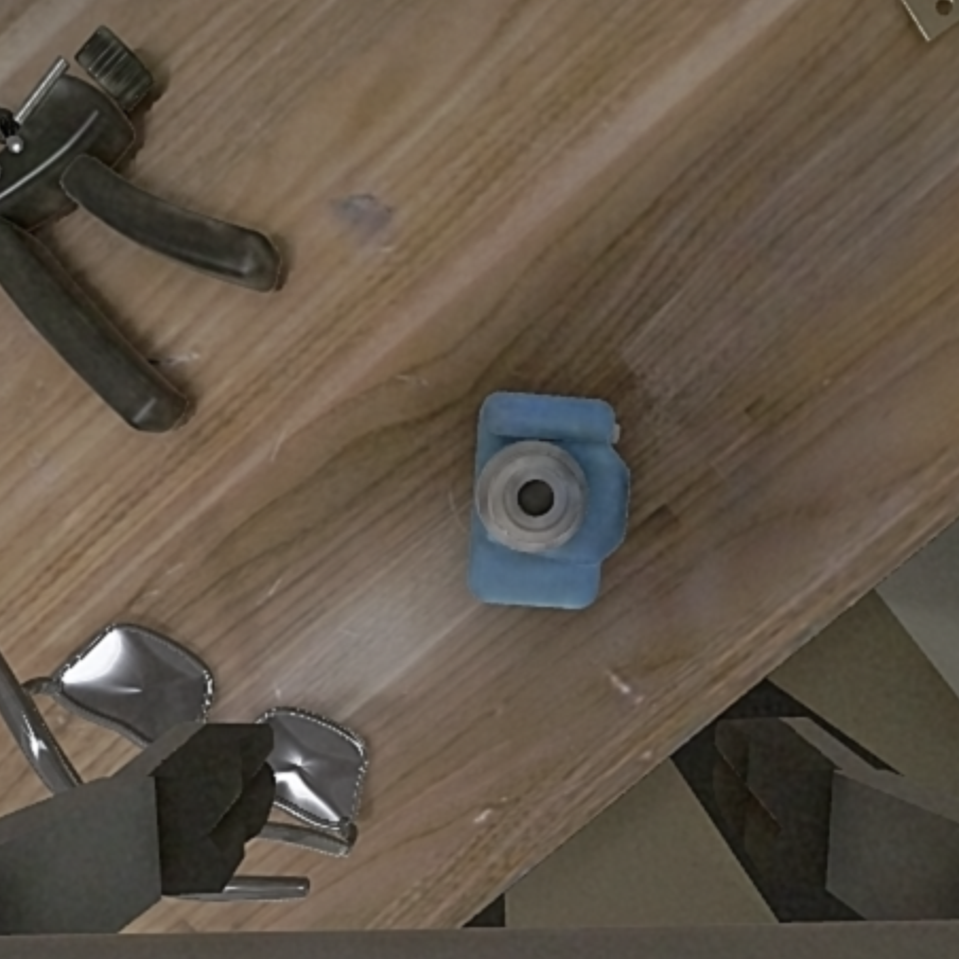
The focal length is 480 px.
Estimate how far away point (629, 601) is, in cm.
20.9
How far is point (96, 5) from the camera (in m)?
0.19
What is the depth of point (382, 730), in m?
0.21
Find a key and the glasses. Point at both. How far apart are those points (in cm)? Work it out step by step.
Key: pixel (932, 24), depth ≈ 19.3 cm
Glasses: pixel (147, 682), depth ≈ 20.2 cm
Difference in the image plane ≈ 42.1 cm
Depth difference = 20.2 − 19.3 = 0.9 cm
Straight-line distance = √(difference in the image plane² + depth difference²) = √(42.1² + 0.9²) = 42.1 cm
